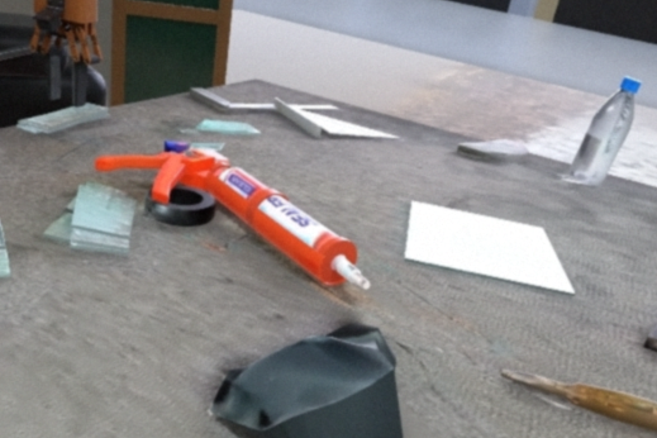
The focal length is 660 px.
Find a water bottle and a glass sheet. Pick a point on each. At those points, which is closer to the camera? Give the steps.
Water bottle: at (615, 125), depth ~ 118.5 cm
Glass sheet: at (428, 234), depth ~ 86.4 cm
Depths: 86.4 < 118.5
Closer: glass sheet
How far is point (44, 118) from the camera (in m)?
0.982
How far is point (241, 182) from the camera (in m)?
0.793
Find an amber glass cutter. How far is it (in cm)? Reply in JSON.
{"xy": [586, 399], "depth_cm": 56.9}
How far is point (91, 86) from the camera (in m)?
1.640
